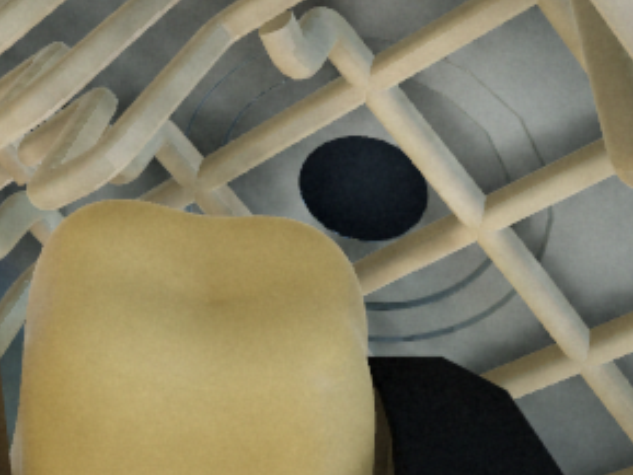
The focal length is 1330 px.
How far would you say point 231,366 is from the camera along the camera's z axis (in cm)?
12.1

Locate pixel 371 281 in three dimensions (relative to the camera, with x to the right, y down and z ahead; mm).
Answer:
(7, 6, 185)

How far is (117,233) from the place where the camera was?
134 mm

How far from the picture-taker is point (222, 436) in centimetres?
12.1

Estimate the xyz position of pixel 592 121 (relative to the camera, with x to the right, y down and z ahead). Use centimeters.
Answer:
(3.5, -1.5, 17.2)

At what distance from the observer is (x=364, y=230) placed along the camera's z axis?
0.731 ft

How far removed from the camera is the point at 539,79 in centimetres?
17.0

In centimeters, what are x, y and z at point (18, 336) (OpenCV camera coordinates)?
(-4.6, 1.5, 20.2)

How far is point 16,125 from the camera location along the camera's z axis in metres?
0.131

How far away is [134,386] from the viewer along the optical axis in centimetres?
11.9

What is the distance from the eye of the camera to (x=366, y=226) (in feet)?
0.729

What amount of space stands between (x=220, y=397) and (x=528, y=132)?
7.1cm

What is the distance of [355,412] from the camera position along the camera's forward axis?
0.409ft

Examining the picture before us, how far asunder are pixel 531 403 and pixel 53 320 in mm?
97

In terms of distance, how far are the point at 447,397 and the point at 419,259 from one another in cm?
5.0
